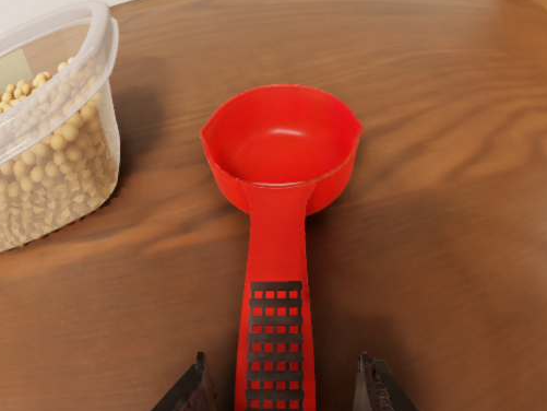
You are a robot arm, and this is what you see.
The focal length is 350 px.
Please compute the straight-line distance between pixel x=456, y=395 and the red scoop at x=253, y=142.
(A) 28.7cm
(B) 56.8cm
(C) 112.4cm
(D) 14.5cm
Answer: D
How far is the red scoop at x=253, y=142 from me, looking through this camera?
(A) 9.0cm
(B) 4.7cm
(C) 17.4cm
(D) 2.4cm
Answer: C
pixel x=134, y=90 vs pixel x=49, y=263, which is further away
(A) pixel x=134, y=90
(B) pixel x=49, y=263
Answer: A
